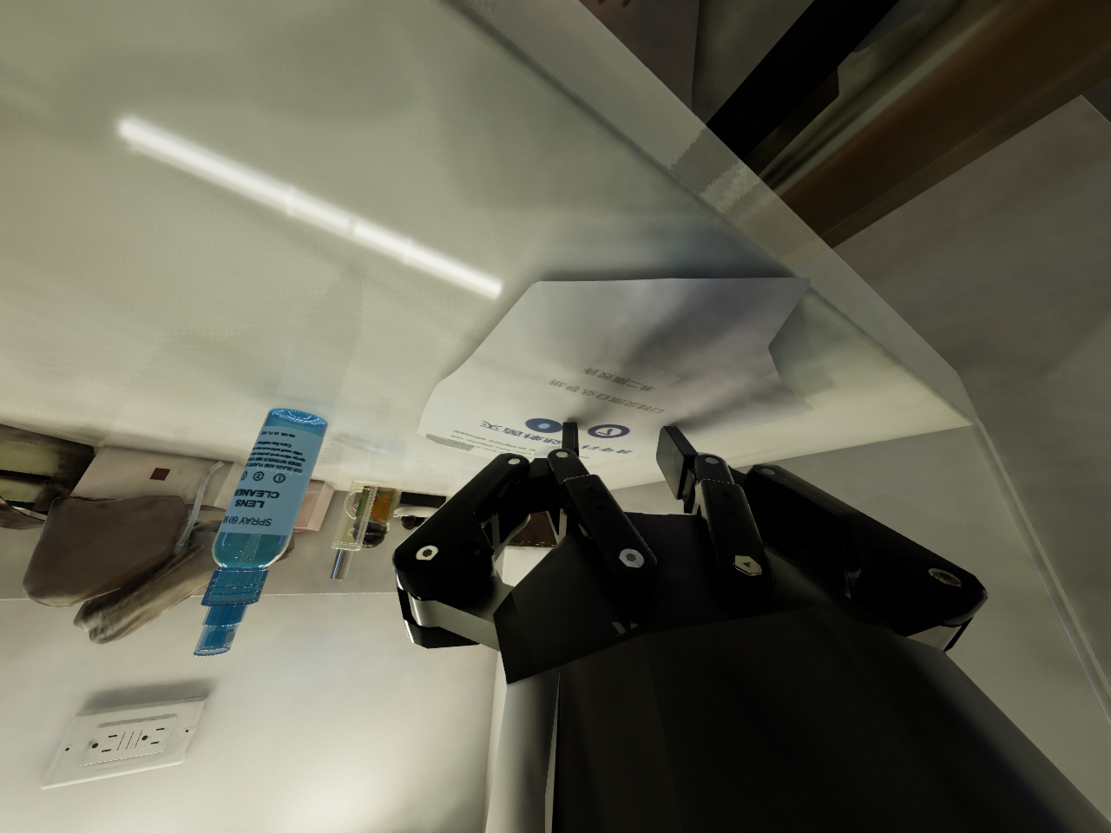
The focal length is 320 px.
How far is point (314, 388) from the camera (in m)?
0.17
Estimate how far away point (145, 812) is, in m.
0.37
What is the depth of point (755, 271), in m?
0.08
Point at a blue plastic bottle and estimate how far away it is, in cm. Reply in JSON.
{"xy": [261, 509], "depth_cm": 17.1}
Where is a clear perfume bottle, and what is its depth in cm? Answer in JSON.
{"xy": [351, 534], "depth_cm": 40.2}
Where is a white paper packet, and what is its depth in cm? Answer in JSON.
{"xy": [625, 397], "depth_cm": 13.4}
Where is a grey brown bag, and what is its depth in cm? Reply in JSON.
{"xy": [115, 577], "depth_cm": 27.0}
